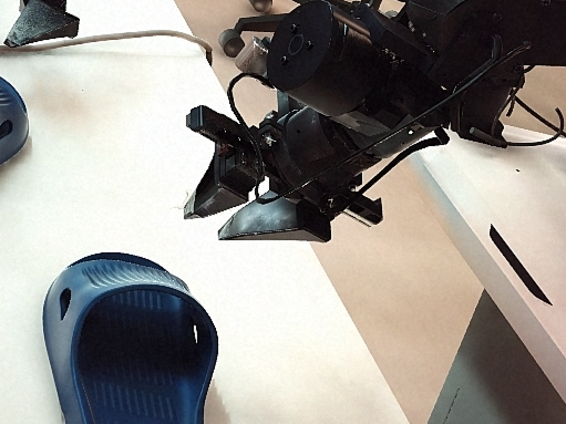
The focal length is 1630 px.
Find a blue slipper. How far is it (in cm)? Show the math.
Location: (111, 385)
Endpoints: (44, 342), (218, 342)
Apparent span = 218 - 44 = 174 px
True span ≈ 12.4 cm
Distance = focal length × true span / apparent span = 1630 × 12.4 / 174 = 116.2 cm
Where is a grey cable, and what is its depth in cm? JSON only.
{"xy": [203, 43], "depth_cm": 177.5}
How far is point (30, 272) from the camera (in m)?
1.248
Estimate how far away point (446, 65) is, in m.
1.004
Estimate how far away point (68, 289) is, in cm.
117.3
